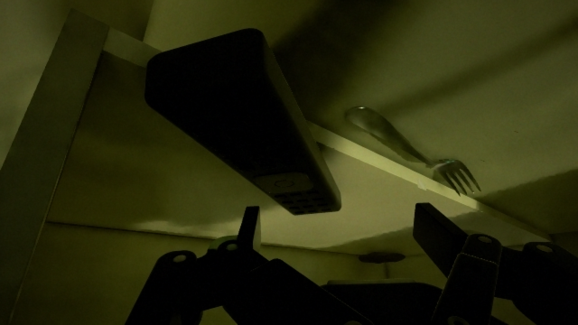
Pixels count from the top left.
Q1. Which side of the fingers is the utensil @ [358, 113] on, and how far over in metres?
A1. right by 0.016 meters

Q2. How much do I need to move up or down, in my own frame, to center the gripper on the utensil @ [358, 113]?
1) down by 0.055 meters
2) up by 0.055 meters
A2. 2) up by 0.055 meters

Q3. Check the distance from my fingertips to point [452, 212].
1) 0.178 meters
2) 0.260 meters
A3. 2) 0.260 meters

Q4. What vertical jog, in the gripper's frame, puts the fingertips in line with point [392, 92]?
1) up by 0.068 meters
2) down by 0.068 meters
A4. 1) up by 0.068 meters

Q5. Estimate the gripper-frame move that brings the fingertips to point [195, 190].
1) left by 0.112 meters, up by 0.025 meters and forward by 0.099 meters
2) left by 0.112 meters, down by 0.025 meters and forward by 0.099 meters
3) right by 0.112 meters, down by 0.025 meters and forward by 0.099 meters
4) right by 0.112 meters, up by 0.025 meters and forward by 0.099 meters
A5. 2) left by 0.112 meters, down by 0.025 meters and forward by 0.099 meters

